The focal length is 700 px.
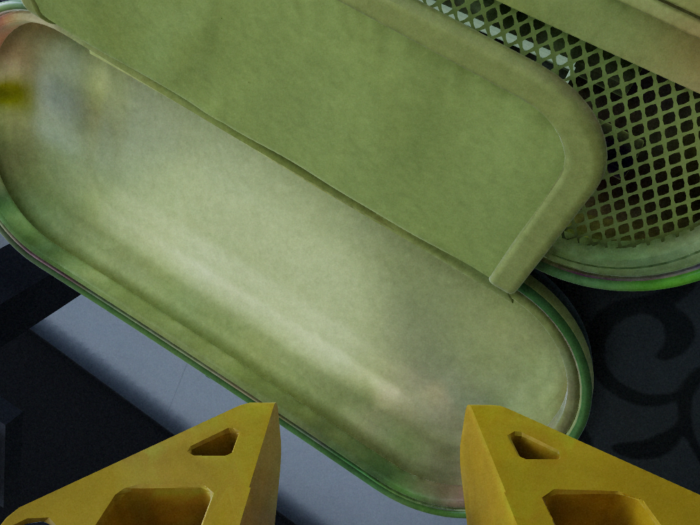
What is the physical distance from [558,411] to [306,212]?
10.0cm

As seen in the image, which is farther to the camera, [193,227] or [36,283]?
[36,283]

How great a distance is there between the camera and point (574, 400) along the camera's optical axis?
0.195 metres

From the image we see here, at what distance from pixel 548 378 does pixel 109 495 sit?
0.544 ft

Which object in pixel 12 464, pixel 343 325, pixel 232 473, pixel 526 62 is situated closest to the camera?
pixel 232 473

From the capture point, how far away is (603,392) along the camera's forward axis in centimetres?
21.7

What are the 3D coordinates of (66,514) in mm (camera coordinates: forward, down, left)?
(76, 27, 31)

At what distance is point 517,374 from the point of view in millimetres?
224

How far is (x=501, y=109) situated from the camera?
12.6 centimetres

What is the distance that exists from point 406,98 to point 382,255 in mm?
93

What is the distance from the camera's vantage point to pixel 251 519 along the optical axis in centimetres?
8.2

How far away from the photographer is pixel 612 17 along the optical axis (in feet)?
0.465

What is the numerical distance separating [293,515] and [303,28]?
3.229 feet

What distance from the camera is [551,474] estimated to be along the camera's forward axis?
0.271ft

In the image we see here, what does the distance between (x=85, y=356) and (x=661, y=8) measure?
41.60 inches

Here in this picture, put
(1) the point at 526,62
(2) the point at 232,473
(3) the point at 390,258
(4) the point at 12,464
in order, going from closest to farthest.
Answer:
(2) the point at 232,473, (1) the point at 526,62, (3) the point at 390,258, (4) the point at 12,464

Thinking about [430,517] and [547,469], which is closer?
[547,469]

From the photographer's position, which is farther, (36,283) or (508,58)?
(36,283)

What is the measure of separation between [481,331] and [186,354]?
10.7cm

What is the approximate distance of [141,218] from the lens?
264 millimetres

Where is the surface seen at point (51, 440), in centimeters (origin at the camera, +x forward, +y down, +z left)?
(90.7, 23.1, 38.7)

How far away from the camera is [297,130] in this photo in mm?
170

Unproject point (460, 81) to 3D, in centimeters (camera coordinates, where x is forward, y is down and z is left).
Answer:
(12.6, -3.3, -2.0)
